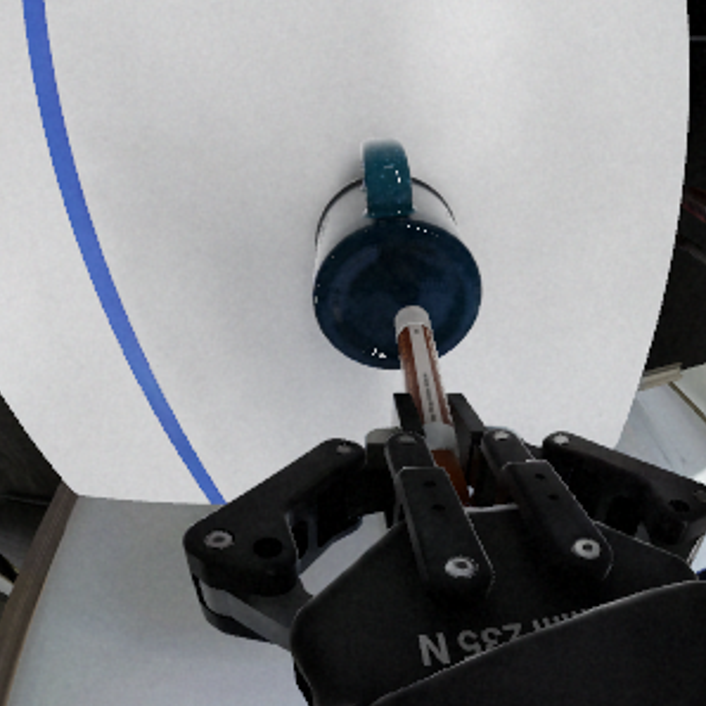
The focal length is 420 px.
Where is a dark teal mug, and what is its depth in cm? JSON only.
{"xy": [392, 240], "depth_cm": 21.1}
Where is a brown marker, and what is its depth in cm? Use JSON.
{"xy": [420, 342], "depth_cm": 18.8}
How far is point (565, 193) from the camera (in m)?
0.295
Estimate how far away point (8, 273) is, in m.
0.305
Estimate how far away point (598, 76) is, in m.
0.250
